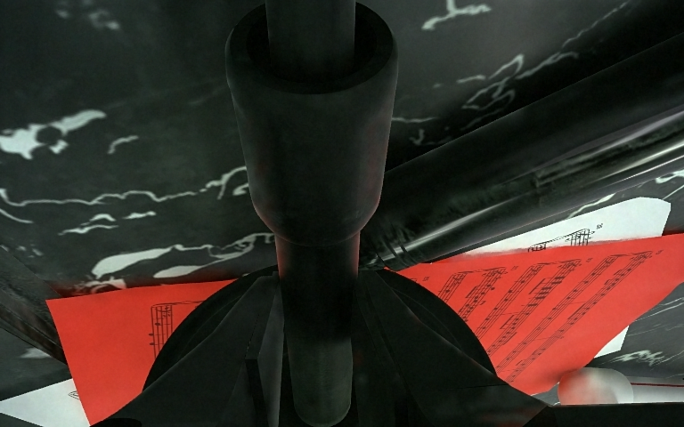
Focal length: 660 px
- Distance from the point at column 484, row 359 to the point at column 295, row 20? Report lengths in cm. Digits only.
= 14.9
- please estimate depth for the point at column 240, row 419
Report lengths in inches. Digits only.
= 3.7
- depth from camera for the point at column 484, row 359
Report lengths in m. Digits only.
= 0.204
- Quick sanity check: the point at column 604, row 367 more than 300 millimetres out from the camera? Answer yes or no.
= Yes
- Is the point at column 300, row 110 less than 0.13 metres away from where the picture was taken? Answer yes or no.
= Yes
